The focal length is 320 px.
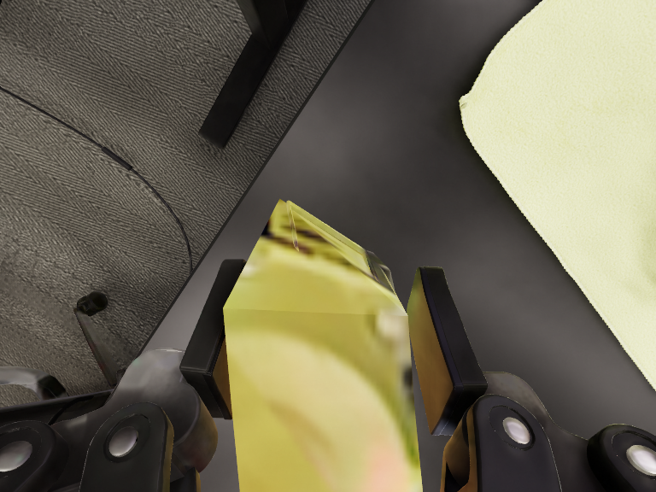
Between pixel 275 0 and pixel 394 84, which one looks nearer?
pixel 394 84

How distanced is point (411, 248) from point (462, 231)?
3.8 cm

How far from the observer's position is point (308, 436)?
0.247ft

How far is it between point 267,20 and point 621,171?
70.1cm

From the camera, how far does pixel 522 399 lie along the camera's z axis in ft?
0.21

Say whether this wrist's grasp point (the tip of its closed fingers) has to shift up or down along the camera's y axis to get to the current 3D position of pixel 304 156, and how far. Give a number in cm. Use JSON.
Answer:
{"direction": "up", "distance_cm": 6.9}

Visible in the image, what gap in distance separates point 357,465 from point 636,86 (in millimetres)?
273

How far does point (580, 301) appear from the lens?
239 millimetres

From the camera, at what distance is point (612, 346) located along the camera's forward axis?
24.7 centimetres

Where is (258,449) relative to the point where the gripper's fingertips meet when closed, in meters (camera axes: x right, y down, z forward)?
(-0.017, 0.039, -0.023)

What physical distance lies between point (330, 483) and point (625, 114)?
0.879 feet

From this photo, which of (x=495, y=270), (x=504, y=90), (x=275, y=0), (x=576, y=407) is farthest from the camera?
(x=275, y=0)

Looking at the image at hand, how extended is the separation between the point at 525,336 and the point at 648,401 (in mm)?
120

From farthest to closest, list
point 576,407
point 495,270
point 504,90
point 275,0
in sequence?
point 275,0 > point 576,407 > point 495,270 > point 504,90

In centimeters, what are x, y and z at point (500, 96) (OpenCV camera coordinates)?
(11.1, -9.6, 20.6)

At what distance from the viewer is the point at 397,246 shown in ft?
0.75

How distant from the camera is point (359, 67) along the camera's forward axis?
0.20 metres

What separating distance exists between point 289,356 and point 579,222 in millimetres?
243

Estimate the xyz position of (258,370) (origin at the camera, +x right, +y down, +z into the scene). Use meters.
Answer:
(-0.015, 0.027, 0.071)

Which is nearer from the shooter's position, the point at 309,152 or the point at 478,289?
the point at 309,152

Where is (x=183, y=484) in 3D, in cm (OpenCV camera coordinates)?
(-2.8, 4.6, 6.2)

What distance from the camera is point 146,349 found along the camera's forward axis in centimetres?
24.1

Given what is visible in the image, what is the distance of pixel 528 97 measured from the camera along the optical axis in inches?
8.15

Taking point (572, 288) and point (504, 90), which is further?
point (572, 288)

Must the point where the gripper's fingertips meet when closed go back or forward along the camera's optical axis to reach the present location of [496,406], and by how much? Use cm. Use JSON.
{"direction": "back", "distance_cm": 4.2}

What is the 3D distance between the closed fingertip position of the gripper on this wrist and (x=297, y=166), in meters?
0.13

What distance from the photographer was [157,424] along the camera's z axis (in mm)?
52
